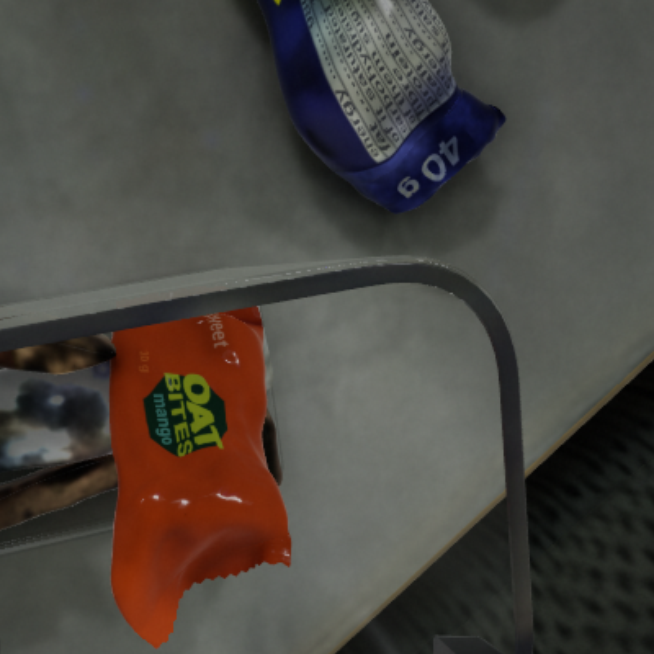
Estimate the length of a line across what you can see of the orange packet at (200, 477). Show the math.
Physical span ≈ 4.2 cm
Edge pixels: (118, 488), (267, 469)
Apparent span = sqrt((267 - 118)^2 + (488 - 469)^2) = 150 px
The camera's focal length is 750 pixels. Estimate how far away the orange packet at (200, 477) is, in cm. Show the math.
Distance = focal length * physical span / apparent span = 750 * 4.2 / 150 = 21.0 cm
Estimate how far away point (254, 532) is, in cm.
20.2
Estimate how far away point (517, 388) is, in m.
0.14
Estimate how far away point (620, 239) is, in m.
0.30
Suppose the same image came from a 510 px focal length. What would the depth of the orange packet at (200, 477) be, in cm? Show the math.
Distance = focal length * physical span / apparent span = 510 * 4.2 / 150 = 14.3 cm
